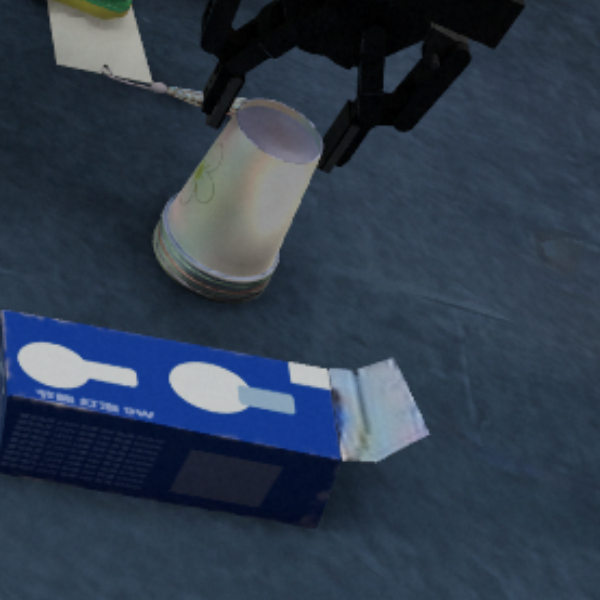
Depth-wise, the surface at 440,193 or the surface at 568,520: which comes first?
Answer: surface at 568,520
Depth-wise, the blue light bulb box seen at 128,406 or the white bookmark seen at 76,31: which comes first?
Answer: blue light bulb box
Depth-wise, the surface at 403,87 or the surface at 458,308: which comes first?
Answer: surface at 403,87
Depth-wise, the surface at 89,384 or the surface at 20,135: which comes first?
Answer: surface at 89,384
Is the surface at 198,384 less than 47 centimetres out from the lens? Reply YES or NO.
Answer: NO
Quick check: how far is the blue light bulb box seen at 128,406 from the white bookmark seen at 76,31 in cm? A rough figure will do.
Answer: 36
